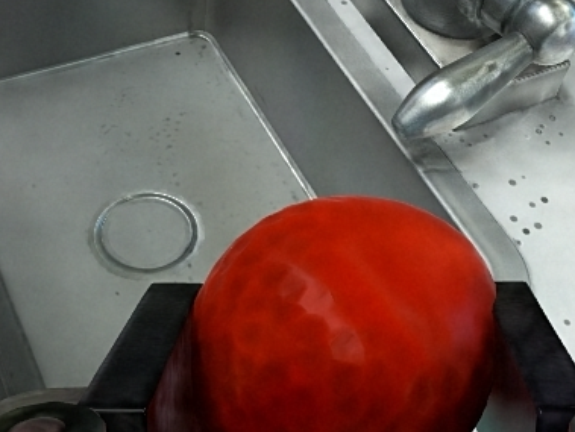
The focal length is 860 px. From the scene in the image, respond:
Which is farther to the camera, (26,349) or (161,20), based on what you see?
(161,20)

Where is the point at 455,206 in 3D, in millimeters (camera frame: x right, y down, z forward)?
(58, -3, 293)

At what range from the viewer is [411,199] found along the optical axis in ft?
1.015

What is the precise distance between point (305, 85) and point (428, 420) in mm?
275

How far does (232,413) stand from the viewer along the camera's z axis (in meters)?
0.102

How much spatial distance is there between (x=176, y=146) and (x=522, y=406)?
0.311 meters

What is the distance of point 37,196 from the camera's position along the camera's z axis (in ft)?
1.190

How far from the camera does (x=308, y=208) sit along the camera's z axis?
4.15 inches

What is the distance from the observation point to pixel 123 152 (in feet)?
1.249

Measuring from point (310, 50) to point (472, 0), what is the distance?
75 mm

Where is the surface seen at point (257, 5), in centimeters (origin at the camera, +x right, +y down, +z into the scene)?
(-1.3, -9.2, 37.8)

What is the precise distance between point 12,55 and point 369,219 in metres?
0.324

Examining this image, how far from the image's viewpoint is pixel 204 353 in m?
0.104

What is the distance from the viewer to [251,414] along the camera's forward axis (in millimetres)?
100

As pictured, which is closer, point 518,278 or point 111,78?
point 518,278

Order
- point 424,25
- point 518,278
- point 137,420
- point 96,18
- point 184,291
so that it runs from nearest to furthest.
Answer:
point 137,420
point 184,291
point 518,278
point 424,25
point 96,18

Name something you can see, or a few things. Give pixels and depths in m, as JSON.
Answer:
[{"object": "red rounded fruit", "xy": [369, 308], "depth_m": 0.094}, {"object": "faucet handle", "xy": [521, 9], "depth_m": 0.287}]

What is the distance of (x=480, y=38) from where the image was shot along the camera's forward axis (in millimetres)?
319
